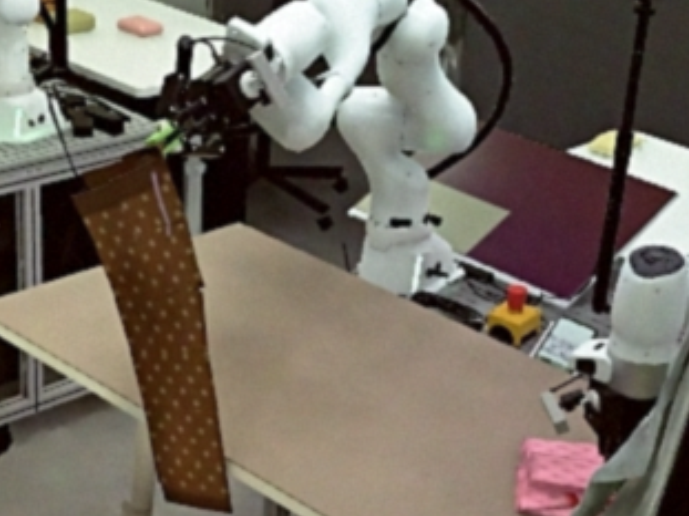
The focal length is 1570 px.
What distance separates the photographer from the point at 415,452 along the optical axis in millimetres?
2234

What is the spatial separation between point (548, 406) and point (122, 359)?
745 mm

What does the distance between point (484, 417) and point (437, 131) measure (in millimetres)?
682

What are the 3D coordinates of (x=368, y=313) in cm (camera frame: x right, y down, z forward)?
(4.1, 9.4, 264.7)

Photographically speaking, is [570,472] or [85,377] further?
[85,377]

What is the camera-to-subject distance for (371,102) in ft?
9.394

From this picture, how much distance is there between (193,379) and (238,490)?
1.658 meters

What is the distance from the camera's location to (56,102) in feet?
12.235

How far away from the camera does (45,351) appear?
2446 millimetres

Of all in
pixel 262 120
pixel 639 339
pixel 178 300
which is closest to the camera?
pixel 639 339

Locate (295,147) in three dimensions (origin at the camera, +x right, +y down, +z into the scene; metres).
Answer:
(-0.071, -0.161, 2.288)

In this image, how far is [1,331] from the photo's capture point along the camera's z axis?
8.277 ft

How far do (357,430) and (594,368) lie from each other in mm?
433

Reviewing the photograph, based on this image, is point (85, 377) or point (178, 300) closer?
point (178, 300)

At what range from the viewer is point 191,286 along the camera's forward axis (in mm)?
2084

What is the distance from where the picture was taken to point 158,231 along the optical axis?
207.4 cm

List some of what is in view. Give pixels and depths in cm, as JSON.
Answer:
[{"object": "brown polka-dot cloth", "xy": [182, 446], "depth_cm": 220.7}, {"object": "emergency stop button", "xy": [510, 313], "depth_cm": 286.4}]

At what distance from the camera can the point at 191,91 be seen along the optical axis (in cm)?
210.6
